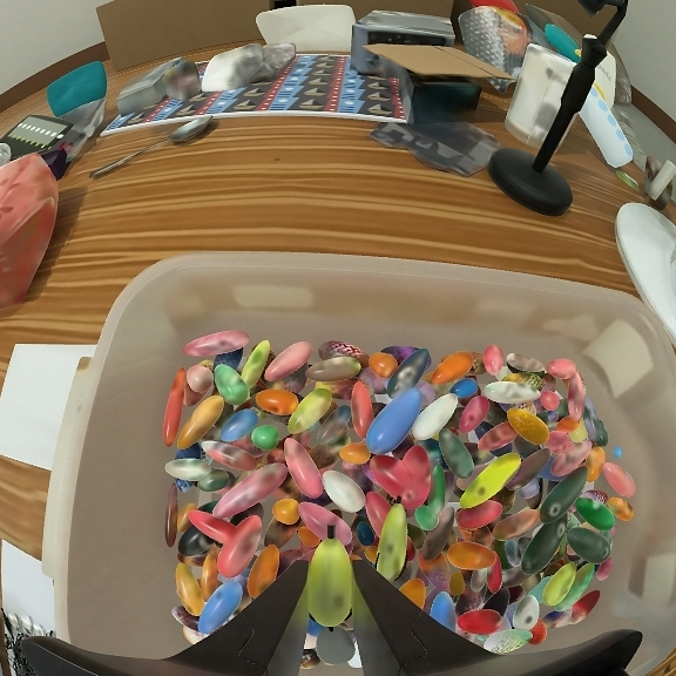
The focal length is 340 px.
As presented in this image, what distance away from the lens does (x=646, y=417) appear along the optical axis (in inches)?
5.51

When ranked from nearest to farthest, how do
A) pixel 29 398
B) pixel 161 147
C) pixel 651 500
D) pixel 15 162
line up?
pixel 651 500, pixel 29 398, pixel 15 162, pixel 161 147

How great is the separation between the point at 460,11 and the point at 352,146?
0.882 metres

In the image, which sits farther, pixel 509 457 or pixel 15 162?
pixel 15 162

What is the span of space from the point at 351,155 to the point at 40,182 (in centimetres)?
35.0

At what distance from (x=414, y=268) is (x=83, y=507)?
17.2cm

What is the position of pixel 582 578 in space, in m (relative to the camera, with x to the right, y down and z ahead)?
(0.137, 0.132, 0.117)

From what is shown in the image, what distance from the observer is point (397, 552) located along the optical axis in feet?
0.394

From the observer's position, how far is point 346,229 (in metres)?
0.273

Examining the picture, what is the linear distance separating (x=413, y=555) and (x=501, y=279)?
13.6 centimetres

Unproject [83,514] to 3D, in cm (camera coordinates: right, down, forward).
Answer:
(-9.8, 6.9, 9.2)

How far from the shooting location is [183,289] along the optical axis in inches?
5.92

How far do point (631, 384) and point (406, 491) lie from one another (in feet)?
0.534

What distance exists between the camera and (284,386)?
0.562ft

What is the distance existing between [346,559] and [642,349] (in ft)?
0.676

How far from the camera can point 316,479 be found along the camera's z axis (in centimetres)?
13.7

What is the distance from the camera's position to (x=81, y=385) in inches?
4.41

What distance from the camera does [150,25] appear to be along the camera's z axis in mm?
488

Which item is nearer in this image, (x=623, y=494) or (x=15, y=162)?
(x=623, y=494)

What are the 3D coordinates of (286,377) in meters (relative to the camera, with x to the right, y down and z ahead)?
(-0.026, 0.020, 0.171)

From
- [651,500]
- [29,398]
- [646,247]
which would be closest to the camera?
[651,500]

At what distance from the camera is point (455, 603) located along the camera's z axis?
135mm

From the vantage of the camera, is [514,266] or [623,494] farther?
[514,266]
